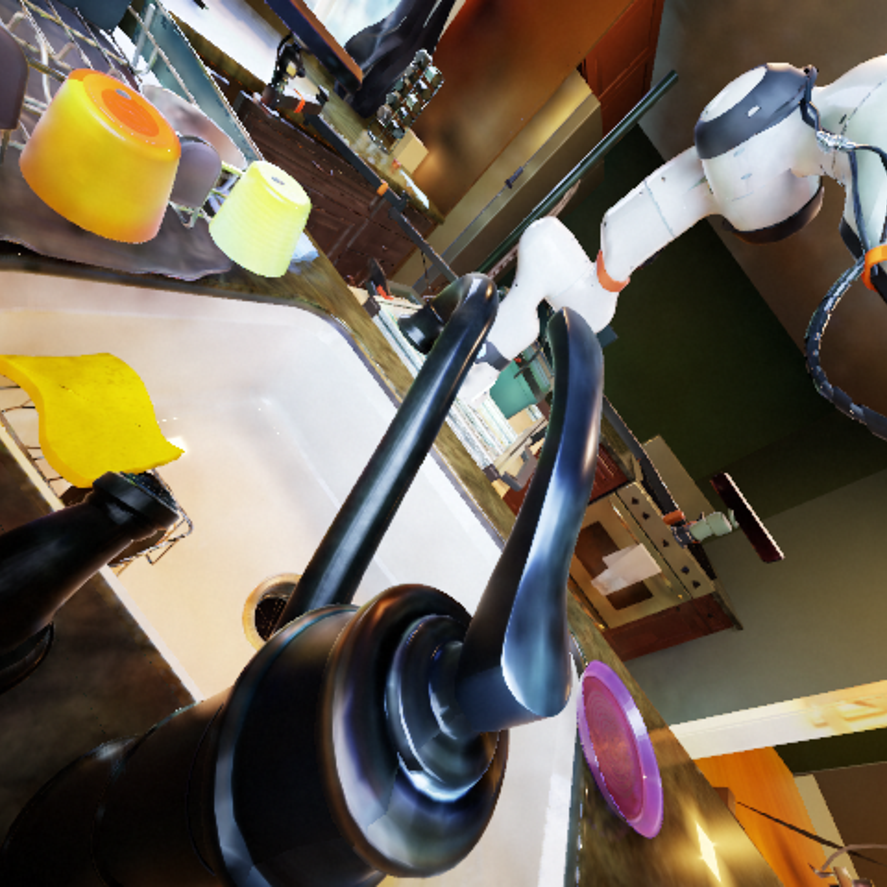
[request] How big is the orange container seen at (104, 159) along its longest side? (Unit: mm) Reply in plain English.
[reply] 103 millimeters, roughly.
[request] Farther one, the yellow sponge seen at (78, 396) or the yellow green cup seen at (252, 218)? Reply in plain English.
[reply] That would be the yellow green cup.
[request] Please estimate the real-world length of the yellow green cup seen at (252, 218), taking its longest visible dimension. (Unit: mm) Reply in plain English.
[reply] Roughly 102 millimeters.
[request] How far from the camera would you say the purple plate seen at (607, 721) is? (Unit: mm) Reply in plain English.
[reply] It's roughly 517 millimeters from the lens.
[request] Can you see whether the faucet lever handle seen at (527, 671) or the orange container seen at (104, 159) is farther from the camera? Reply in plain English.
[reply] My answer is the orange container.
